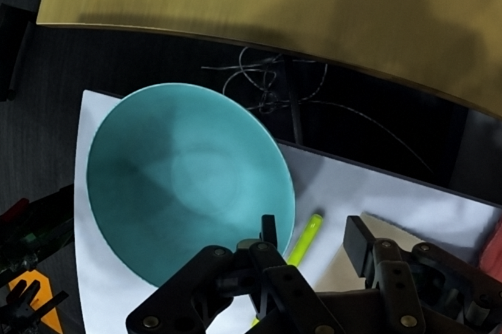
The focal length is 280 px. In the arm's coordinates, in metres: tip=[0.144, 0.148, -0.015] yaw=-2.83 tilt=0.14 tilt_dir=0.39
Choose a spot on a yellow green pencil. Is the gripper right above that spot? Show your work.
Yellow green pencil: at (307, 235)
Spot straight below the gripper: (307, 187)
Error right in the image ≈ 0.003 m
Error up in the image ≈ -0.041 m
Image right, in the arm's axes = (cos(yaw), sin(yaw)) = (cos(-2.83), sin(-2.83)) = (-0.952, -0.307)
Image up, in the arm's axes = (-sin(yaw), cos(yaw)) = (0.307, -0.952)
Move = error right · image right + error up · image up = 0.003 · (-0.952, -0.307) + (-0.041) · (0.307, -0.952) = (-0.015, 0.038) m
Target = tip + move = (0.144, 0.148) + (-0.015, 0.038) = (0.129, 0.186) m
Length of the move = √((-0.015)² + 0.038²) = 0.041 m
Lined up (within 0.02 m)? 0.041 ≥ 0.02, so no
